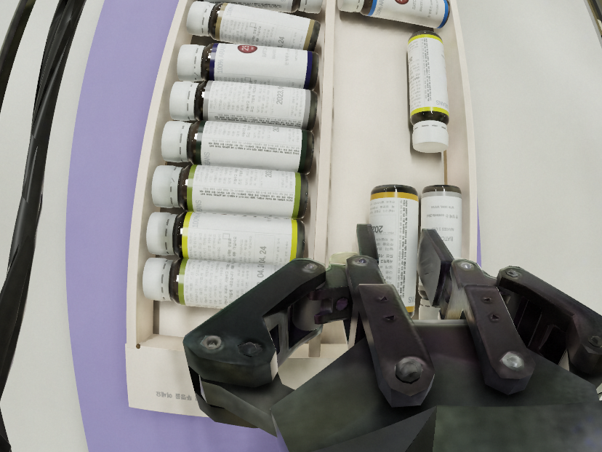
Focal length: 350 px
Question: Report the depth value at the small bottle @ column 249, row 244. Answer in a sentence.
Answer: It's roughly 0.166 m from the lens.

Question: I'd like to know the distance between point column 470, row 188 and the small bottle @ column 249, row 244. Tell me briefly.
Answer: Roughly 0.125 m.

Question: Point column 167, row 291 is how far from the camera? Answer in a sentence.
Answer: It's 0.161 m away.

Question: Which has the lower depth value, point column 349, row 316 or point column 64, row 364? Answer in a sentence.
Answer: Point column 349, row 316 is closest.

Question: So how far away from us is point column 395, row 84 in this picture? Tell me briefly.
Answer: About 0.210 m from the camera.

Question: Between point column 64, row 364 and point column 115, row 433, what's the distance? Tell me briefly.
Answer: Just about 0.052 m.

